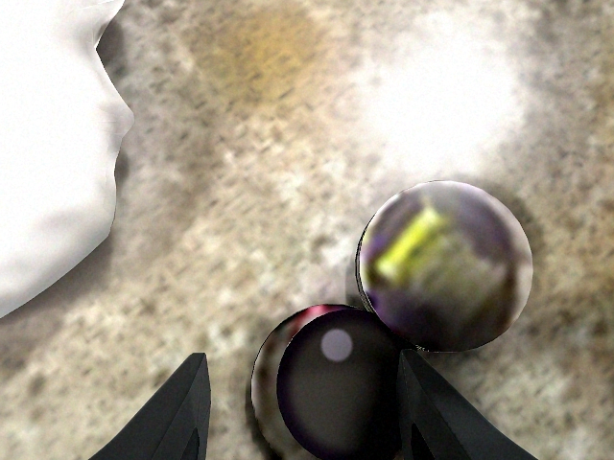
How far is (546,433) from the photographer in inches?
4.66

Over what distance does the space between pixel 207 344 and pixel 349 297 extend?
0.036 meters

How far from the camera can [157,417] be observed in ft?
0.259

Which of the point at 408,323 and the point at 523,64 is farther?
the point at 523,64

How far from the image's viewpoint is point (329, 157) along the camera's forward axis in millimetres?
132

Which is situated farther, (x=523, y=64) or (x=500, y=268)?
(x=523, y=64)

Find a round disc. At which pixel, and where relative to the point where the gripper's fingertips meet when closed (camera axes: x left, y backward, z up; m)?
(276, 426), offset (0.006, -0.001, -0.013)

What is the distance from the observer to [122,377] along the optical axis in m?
0.119

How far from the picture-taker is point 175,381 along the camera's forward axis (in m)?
0.091

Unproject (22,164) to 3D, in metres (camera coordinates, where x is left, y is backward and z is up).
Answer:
(0.056, -0.098, 0.013)

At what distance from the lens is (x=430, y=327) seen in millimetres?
114

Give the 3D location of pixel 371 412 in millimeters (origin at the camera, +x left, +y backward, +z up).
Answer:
(-14, -111, -41)

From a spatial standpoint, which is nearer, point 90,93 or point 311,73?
point 90,93

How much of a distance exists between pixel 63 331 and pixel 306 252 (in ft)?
0.202

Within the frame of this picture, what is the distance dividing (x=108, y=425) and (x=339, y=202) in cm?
7.7

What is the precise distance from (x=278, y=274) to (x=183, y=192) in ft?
0.107

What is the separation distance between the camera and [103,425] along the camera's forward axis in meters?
0.116

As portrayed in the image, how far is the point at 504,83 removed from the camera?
138 millimetres
